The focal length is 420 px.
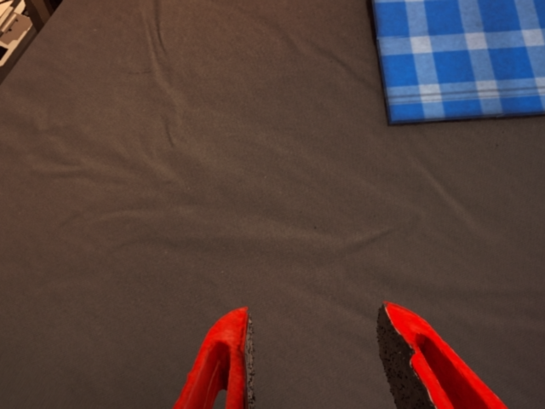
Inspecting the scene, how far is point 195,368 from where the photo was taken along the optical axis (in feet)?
0.244

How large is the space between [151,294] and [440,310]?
180 millimetres

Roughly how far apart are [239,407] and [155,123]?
0.842ft

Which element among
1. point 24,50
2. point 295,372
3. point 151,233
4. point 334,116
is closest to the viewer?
point 295,372

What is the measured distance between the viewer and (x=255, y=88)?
0.299m

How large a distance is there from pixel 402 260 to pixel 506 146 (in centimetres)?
10.9

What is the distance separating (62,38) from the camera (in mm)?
312

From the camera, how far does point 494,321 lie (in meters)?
0.254

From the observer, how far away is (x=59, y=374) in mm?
247

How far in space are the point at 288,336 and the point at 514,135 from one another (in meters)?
0.204

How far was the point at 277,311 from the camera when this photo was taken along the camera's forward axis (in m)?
0.257

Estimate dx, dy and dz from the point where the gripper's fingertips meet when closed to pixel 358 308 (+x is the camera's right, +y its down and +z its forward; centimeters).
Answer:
(4.2, 3.5, 16.0)

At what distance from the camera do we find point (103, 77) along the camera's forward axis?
0.303 m

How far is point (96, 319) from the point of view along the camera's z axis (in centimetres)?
25.6

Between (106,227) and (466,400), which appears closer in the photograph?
(466,400)

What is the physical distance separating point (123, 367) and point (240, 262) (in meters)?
0.094

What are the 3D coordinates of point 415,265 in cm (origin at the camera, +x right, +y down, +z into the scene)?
(9.0, 3.8, 26.4)

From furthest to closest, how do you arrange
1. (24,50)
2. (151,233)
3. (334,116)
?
(24,50)
(334,116)
(151,233)

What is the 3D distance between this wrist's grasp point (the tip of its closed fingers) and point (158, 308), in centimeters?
18.4

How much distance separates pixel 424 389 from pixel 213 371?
4.0 centimetres

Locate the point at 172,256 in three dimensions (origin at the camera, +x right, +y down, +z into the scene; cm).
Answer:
(-6.5, 3.4, 26.6)

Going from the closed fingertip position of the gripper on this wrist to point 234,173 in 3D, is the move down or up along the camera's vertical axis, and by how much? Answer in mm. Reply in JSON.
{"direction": "up", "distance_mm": 50}

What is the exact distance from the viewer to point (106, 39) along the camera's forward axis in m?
0.312

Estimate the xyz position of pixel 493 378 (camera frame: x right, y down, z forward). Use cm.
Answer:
(12.9, 10.2, 24.6)

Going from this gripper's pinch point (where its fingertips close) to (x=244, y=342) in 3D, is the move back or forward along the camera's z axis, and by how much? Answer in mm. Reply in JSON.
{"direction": "back", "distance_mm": 17}

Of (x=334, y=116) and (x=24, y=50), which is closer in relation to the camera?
(x=334, y=116)
